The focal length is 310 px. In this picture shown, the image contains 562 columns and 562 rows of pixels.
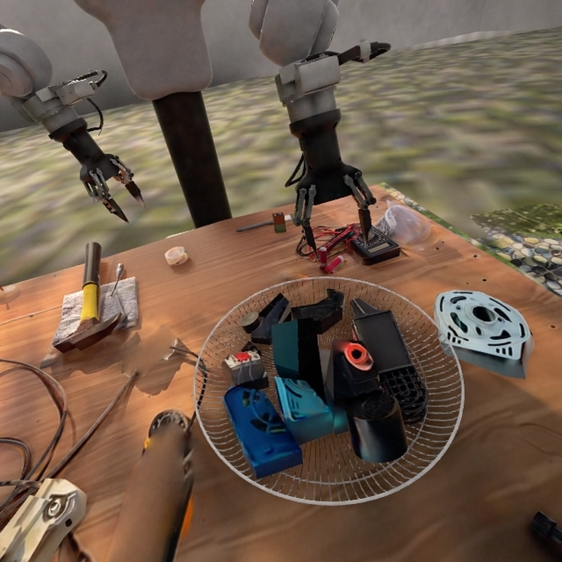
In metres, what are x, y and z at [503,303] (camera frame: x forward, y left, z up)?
(0.501, -0.359, -0.036)

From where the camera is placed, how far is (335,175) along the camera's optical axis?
426 mm

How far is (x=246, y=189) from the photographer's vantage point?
223.7 cm

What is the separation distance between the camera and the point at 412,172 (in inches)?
81.30

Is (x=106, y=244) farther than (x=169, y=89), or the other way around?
(x=106, y=244)

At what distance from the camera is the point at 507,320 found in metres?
0.476

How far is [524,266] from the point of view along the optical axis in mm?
1254

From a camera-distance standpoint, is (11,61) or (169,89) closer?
(11,61)

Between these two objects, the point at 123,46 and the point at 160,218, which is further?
the point at 160,218

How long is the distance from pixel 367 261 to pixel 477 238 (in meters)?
1.088

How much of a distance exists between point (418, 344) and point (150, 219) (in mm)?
2023

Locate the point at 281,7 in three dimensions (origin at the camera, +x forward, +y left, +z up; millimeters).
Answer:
(326, 0, 287)

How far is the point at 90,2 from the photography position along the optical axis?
59.9cm

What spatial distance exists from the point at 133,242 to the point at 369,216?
1.776 metres

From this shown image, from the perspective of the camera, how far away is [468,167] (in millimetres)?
1994

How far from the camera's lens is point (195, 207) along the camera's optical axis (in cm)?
95.0

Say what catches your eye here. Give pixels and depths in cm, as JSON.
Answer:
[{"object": "white slotted cover", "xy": [489, 319], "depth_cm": 48.9}, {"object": "black casing", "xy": [354, 399], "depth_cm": 34.4}, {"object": "teal black block", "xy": [305, 385], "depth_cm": 37.2}, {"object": "cord", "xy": [66, 405], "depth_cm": 46.2}, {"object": "white wire basket", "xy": [332, 504], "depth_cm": 30.4}, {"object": "grey cloth", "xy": [106, 307], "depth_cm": 63.2}]

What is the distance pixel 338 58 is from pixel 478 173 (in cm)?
201.1
